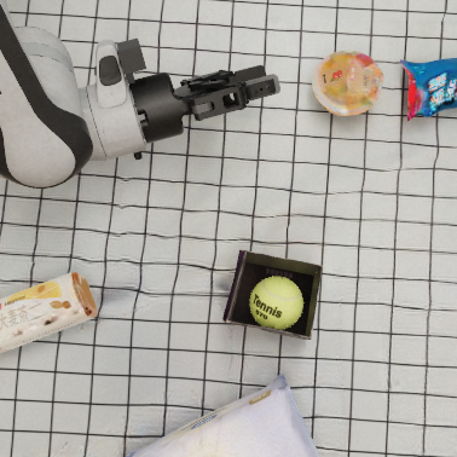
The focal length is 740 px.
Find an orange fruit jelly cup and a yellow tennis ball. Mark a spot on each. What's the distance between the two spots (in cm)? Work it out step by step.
Orange fruit jelly cup: pixel (333, 86), depth ≈ 95.5 cm
Yellow tennis ball: pixel (271, 308), depth ≈ 89.5 cm
Gap in the image plane ≈ 29.6 cm
Depth gap = 95.5 − 89.5 = 6.0 cm
Total distance = √(gap in the image plane² + depth gap²) = √(29.6² + 6.0²) = 30.2 cm
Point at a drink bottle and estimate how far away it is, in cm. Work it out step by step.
Pixel: (9, 312)
Edge pixels: (21, 290), (39, 338)
Size in pixels = √((39 − 21)² + (338 − 290)²) = 51 px
Real size ≈ 6.6 cm
Distance = focal length × real size / size in pixels = 740 × 6.6 / 51 = 95.8 cm
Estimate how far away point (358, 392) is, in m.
0.95
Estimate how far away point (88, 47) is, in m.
1.02
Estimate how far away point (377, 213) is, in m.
0.98
